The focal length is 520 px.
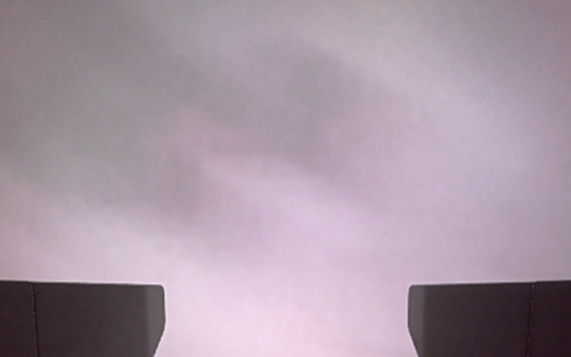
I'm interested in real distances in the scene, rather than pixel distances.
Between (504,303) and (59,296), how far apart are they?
65mm

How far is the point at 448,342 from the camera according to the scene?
0.10 m

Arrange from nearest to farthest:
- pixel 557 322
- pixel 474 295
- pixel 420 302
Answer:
pixel 557 322 → pixel 474 295 → pixel 420 302

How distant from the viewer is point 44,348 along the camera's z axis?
2.85 inches

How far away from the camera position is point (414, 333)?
11.5cm

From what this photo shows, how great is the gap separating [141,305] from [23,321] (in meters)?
0.04

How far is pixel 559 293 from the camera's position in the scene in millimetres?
63

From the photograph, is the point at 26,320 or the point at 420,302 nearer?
the point at 26,320

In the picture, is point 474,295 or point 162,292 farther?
point 162,292

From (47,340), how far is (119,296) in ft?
0.07

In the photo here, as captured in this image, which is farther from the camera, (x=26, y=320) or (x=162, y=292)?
(x=162, y=292)

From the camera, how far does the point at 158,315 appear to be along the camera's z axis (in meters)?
0.12

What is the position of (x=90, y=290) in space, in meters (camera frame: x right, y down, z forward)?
(-0.032, 0.018, 0.085)

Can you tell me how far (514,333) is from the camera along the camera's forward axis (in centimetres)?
7.3

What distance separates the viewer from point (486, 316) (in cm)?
8.1

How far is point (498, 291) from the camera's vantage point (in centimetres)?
7.8

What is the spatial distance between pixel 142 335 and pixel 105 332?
0.054 feet

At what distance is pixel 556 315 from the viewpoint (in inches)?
2.51

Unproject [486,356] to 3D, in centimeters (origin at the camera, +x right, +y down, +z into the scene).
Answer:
(3.2, 2.8, 8.1)

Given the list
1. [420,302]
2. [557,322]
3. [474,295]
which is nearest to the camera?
[557,322]

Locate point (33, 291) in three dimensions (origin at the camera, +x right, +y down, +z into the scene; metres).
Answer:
(-0.034, 0.015, 0.070)
